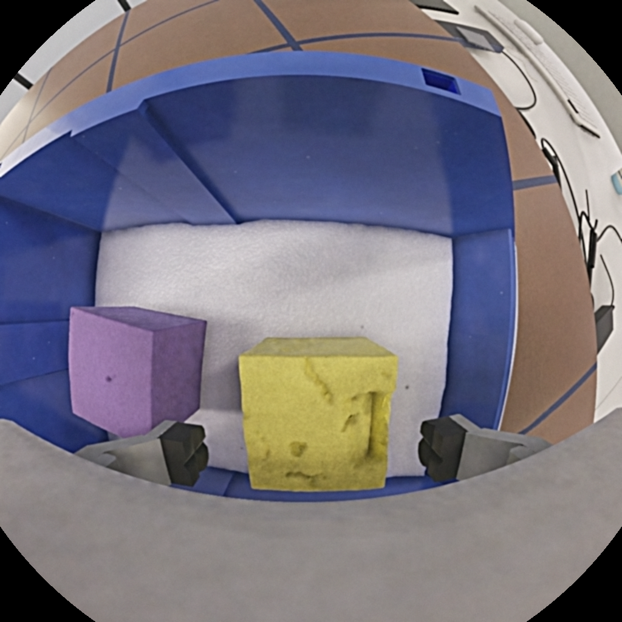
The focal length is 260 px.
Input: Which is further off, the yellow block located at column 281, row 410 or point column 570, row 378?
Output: point column 570, row 378
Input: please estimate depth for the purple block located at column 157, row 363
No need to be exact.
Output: approximately 4 inches
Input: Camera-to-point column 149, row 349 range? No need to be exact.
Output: approximately 4 inches
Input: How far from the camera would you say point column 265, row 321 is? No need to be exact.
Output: approximately 6 inches
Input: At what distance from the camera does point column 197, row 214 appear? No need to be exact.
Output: approximately 5 inches
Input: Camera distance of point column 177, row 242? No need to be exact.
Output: approximately 6 inches
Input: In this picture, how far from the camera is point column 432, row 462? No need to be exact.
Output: approximately 3 inches
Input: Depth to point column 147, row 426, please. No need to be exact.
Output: approximately 4 inches
